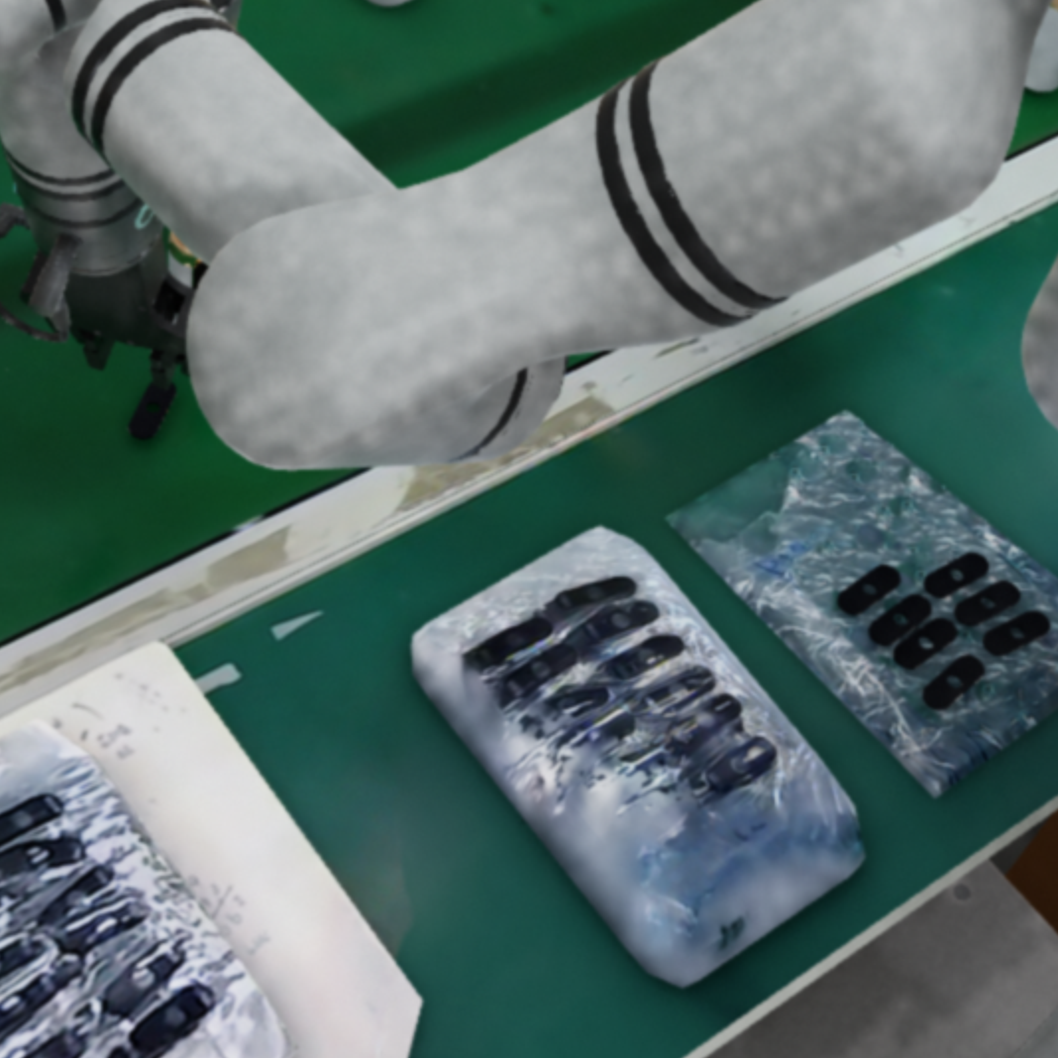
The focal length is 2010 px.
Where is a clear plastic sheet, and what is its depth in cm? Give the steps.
Location: (801, 496)
Edges: (775, 451), (1037, 722)
Span in the image = √((1037 − 775)² + (722 − 451)²) = 377 px
Real span ≈ 20.0 cm
Depth = focal length × real span / span in the image = 2010 × 20.0 / 377 = 106.6 cm
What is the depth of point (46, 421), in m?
1.060
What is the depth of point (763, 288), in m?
0.508
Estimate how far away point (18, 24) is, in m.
0.653
